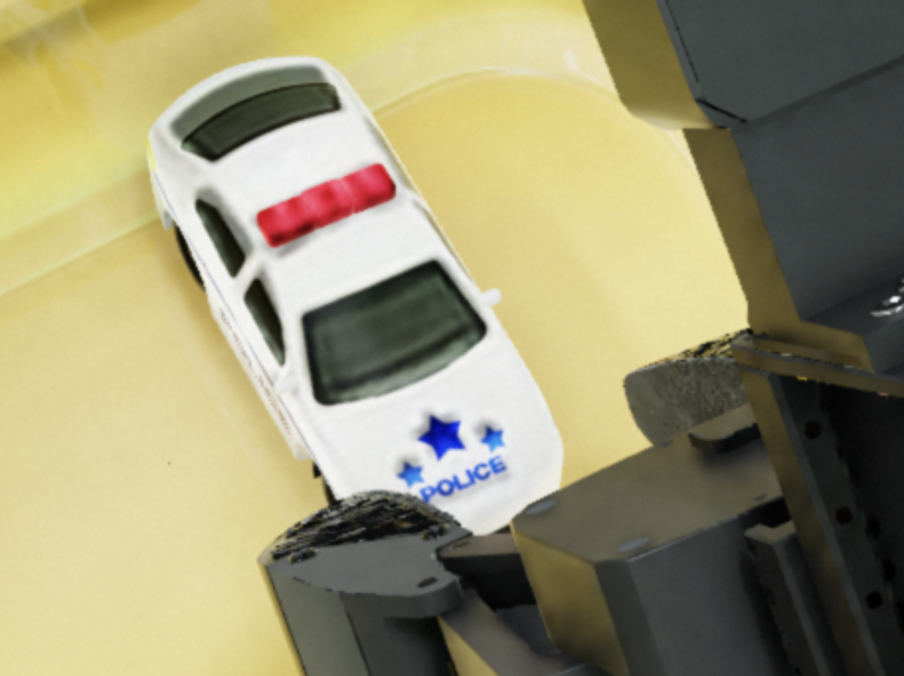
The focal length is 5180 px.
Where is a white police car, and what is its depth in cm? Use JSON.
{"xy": [376, 366], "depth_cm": 88.0}
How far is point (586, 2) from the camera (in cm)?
65.1
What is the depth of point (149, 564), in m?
0.890
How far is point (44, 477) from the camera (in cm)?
89.8
